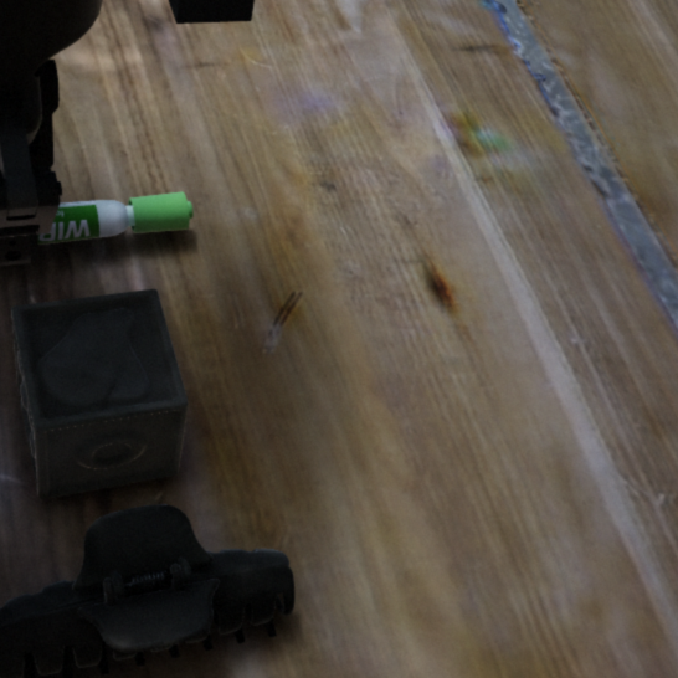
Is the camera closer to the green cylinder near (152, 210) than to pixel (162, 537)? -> No
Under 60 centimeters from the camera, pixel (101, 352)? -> Yes
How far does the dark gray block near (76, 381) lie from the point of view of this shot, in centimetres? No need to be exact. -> ~40 centimeters
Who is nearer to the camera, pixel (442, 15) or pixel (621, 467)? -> Pixel (621, 467)
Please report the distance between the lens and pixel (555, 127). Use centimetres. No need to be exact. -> ~61 centimeters
